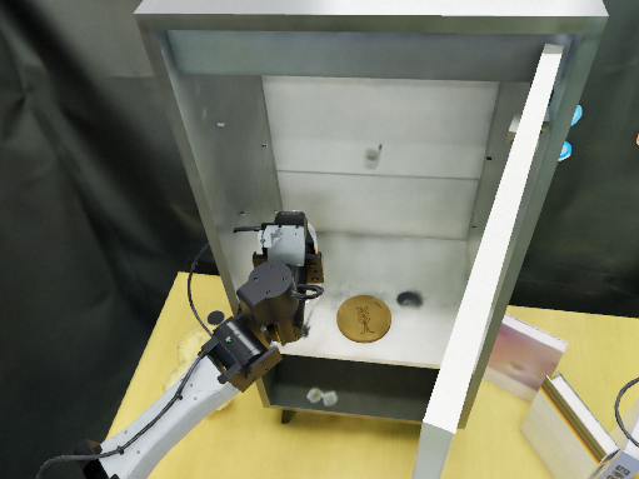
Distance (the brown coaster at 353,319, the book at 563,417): 16 inches
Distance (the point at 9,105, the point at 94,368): 29 inches
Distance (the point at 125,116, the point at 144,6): 34 inches
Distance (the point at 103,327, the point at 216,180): 41 inches
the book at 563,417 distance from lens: 38 inches
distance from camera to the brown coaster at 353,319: 38 inches
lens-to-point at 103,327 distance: 60 inches
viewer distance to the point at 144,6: 19 inches
